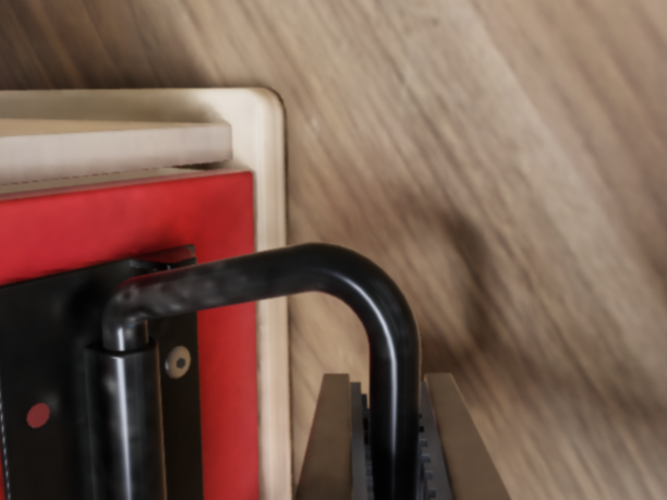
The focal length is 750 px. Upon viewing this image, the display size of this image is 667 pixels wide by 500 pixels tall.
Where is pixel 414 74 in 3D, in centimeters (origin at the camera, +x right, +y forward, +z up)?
(1.7, 15.7, 3.7)

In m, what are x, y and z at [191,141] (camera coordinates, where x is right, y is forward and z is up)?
(-0.031, 0.165, 0.024)

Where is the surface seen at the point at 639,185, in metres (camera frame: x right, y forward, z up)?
(0.055, 0.135, 0.012)

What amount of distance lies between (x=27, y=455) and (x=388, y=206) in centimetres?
8.7

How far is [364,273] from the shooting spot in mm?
112

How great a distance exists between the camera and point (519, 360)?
0.15 meters

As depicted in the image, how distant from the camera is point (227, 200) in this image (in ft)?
0.55

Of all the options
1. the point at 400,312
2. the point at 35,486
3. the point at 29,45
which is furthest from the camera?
the point at 29,45

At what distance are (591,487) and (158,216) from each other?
0.10 m

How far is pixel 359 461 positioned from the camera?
4.36 inches

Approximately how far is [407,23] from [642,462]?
9.9cm

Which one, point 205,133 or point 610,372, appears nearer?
point 610,372

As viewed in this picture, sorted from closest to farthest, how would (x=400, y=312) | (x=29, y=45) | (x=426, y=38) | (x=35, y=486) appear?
(x=400, y=312) → (x=35, y=486) → (x=426, y=38) → (x=29, y=45)

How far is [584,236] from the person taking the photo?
0.14 metres

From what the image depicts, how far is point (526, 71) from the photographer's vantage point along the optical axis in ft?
0.47

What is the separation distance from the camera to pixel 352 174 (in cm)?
17.0

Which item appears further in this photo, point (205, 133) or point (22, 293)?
point (205, 133)

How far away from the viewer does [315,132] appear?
174 millimetres

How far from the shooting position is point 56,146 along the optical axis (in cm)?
13.8

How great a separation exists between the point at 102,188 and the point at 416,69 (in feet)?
0.22

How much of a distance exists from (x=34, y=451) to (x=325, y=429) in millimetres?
53

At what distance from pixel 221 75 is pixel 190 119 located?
1.5 centimetres

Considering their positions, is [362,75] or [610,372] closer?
[610,372]
